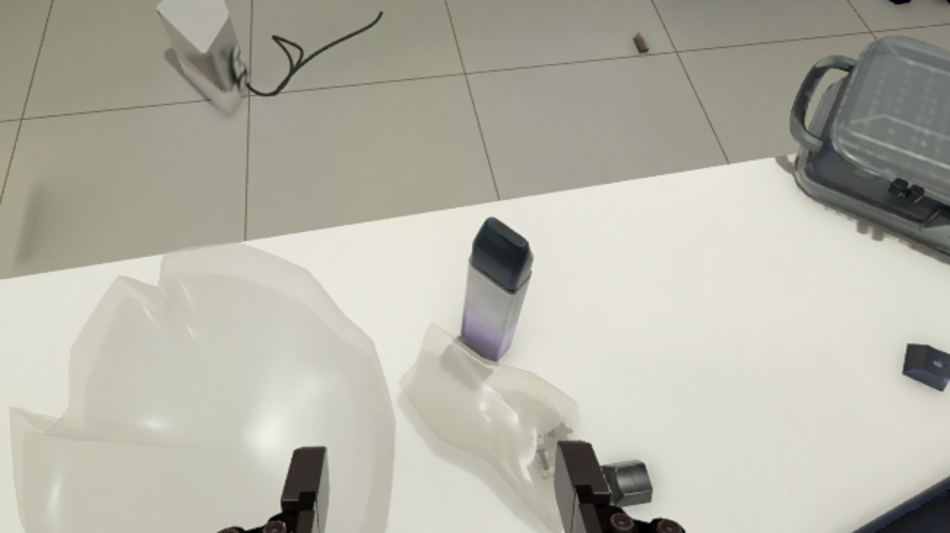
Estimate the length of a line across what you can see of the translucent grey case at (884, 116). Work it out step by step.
Physical size ~ 11.0 cm
Opposite edges: (884, 36), (884, 232)
Apparent size = 232 - 36 = 196 px
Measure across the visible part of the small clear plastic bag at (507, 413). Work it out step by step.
Physical size ~ 4.4 cm
Opposite edges: (473, 455), (538, 376)
Apparent size = sqrt((538 - 473)**2 + (455 - 376)**2) = 102 px
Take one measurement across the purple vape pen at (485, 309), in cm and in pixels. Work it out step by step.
Physical size ~ 2.5 cm
Opposite edges: (463, 304), (518, 317)
Apparent size = sqrt((518 - 463)**2 + (317 - 304)**2) = 57 px
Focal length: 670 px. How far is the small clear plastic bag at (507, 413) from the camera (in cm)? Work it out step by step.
Depth = focal length * physical size / apparent size = 670 * 4.4 / 102 = 28.9 cm
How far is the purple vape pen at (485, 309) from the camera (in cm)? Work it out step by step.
Depth = focal length * physical size / apparent size = 670 * 2.5 / 57 = 29.4 cm
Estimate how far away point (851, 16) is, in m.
1.500
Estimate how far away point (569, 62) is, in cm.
143.6
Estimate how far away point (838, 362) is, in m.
0.322
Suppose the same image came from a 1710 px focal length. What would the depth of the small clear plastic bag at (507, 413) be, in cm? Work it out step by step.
Depth = focal length * physical size / apparent size = 1710 * 4.4 / 102 = 73.8 cm
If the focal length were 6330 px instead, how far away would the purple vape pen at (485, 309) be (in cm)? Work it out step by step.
Depth = focal length * physical size / apparent size = 6330 * 2.5 / 57 = 277.6 cm
